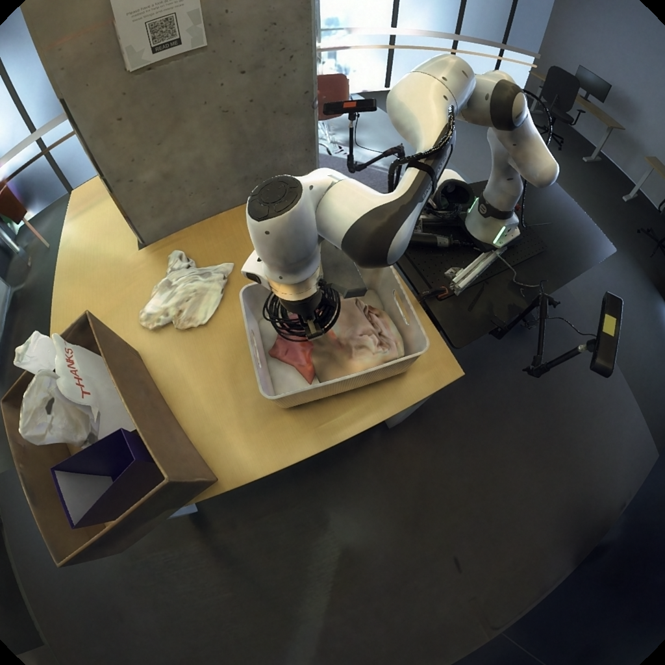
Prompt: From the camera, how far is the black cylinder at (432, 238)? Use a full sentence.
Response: The estimated depth of the black cylinder at (432, 238) from the camera is 952 mm.

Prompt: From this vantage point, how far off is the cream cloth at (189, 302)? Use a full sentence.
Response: The estimated depth of the cream cloth at (189, 302) from the camera is 876 mm.

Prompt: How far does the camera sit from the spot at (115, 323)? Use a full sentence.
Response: The spot at (115, 323) sits 869 mm from the camera.

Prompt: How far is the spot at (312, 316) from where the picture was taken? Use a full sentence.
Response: Relative to the camera, the spot at (312, 316) sits at a depth of 537 mm.

